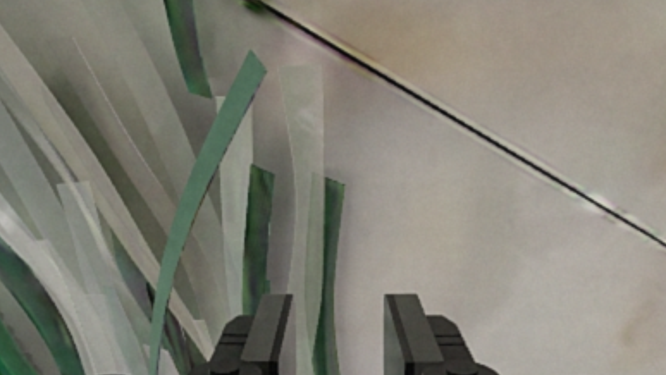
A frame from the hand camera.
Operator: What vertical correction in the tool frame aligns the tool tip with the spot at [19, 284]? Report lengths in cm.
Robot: down by 1.7 centimeters
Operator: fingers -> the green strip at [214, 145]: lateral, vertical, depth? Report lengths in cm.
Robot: left by 3.2 centimeters, up by 3.8 centimeters, forward by 3.7 centimeters
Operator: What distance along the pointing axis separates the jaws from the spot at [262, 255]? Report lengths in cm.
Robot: about 6.2 centimeters
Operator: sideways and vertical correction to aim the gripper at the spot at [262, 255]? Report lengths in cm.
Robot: left by 2.2 centimeters, up by 0.1 centimeters
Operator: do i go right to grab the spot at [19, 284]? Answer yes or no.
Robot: no
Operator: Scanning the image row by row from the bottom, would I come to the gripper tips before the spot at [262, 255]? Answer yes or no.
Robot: yes
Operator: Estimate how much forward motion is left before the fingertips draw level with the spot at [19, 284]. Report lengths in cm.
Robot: about 8.1 centimeters
